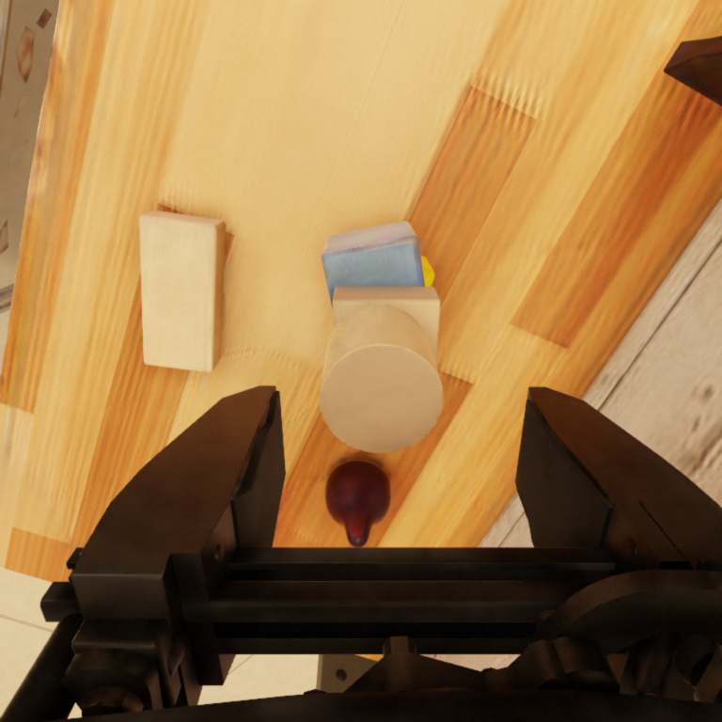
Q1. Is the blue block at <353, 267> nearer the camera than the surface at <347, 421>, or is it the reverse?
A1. The surface at <347, 421>

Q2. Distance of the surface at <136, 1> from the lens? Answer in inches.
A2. ~6.7 inches

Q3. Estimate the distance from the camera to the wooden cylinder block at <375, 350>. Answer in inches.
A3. ~4.4 inches

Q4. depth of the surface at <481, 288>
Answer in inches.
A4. ~8.4 inches

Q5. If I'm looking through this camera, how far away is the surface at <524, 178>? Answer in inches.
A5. ~7.6 inches

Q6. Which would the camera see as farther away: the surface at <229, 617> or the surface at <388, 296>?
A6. The surface at <388, 296>

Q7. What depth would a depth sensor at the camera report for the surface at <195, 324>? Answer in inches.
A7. ~7.9 inches

